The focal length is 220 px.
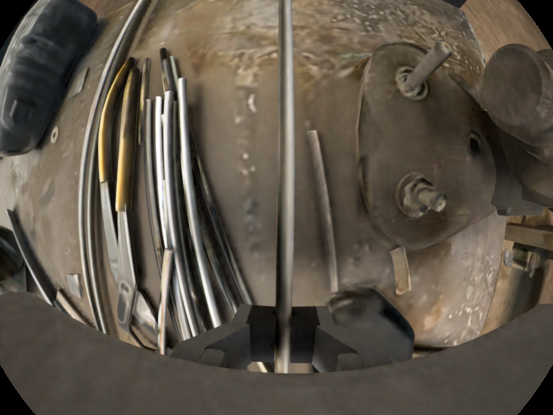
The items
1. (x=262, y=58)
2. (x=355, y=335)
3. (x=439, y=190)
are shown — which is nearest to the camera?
(x=355, y=335)

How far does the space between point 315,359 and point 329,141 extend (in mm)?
115

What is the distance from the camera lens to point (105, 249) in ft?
0.46

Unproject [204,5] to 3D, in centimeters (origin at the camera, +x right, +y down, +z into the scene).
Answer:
(-6.3, -17.7, 12.6)

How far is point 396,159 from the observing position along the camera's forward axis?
0.366ft

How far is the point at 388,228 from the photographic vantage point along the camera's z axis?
118mm

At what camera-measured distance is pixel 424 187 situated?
0.10 metres

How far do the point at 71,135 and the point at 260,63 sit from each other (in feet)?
0.63

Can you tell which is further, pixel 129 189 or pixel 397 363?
pixel 129 189

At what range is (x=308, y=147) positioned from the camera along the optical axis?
0.13 metres

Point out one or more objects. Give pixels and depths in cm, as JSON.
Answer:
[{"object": "short steel rod", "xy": [323, 206], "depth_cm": 12.3}, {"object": "long metal rod", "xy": [282, 217], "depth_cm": 7.1}, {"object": "yellow handled pliers", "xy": [121, 264], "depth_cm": 12.8}, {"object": "steel plate", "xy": [423, 161], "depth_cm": 10.7}]

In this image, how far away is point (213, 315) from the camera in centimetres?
12.3

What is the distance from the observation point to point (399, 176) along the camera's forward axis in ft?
0.37

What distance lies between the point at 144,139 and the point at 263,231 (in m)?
0.10

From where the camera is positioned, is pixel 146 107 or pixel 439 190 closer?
pixel 439 190

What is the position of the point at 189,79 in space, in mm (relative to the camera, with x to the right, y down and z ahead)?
(-62, -92, 130)

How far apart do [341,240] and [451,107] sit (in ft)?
0.39

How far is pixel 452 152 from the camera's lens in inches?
4.02
